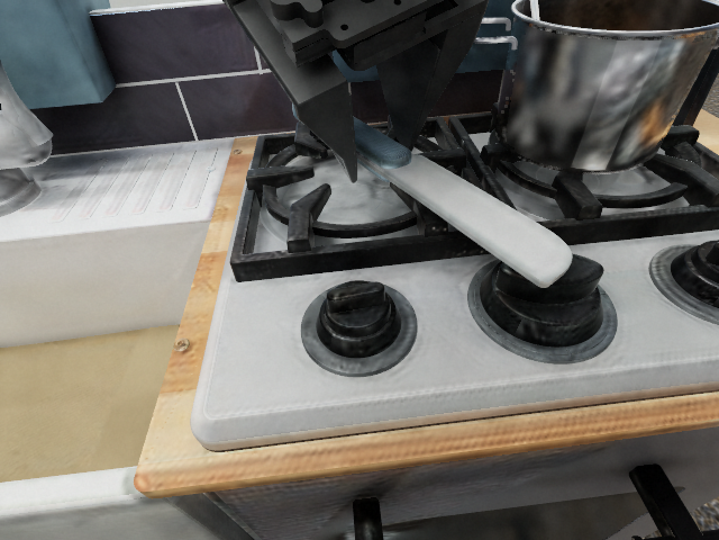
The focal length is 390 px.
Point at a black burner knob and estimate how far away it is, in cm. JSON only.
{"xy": [347, 326], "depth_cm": 14.9}
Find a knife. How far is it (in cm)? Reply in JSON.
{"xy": [524, 250], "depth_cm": 15.3}
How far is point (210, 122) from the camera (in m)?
0.323
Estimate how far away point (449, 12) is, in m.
0.141
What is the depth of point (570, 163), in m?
0.198
